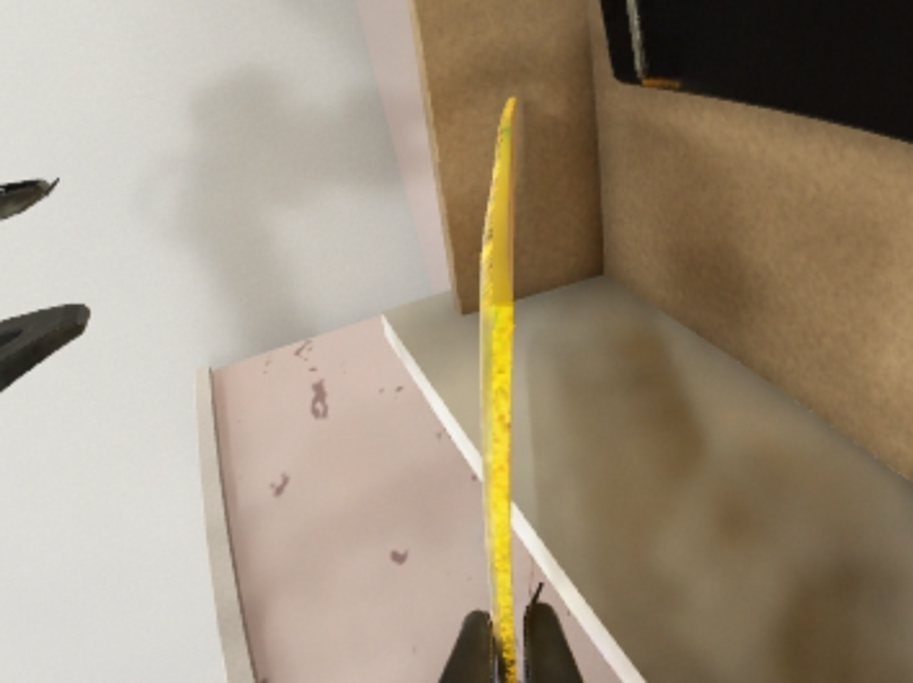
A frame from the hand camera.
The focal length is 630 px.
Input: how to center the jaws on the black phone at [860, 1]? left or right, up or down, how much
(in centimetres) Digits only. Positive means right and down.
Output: [8.8, -10.7]
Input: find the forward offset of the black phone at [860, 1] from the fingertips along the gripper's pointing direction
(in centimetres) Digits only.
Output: 8.8
